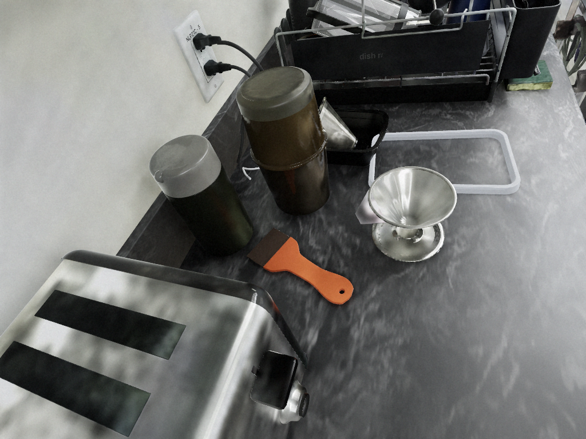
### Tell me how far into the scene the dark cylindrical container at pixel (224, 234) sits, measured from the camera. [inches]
approx. 18.6 inches

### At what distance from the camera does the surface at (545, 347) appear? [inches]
approx. 13.4 inches

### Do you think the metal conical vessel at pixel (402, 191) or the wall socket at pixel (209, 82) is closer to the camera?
the metal conical vessel

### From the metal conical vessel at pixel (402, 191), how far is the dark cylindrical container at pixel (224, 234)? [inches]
approx. 10.3 inches

